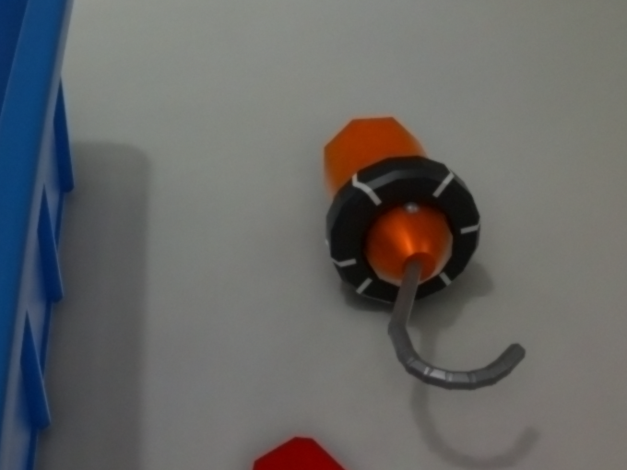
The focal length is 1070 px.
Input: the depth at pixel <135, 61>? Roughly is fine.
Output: I'd say 41 cm.
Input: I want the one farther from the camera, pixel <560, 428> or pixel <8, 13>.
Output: That would be pixel <8, 13>.
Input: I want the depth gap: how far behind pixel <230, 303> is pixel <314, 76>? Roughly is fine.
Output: The gap is 10 cm.
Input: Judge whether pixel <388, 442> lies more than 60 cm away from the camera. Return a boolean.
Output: False
